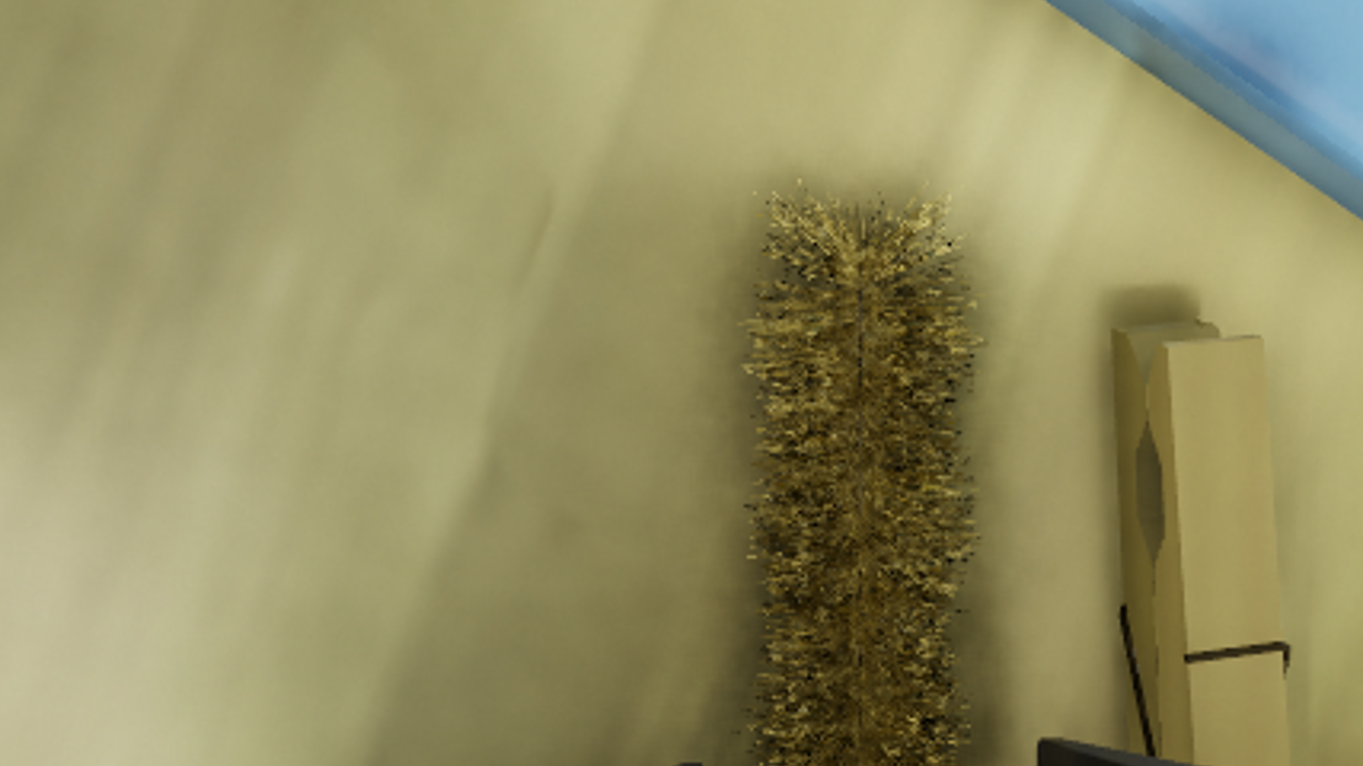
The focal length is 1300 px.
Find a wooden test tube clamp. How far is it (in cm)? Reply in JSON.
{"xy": [1169, 563], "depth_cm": 15.1}
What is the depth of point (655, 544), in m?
0.155
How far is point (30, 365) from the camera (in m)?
0.144
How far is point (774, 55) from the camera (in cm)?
15.2
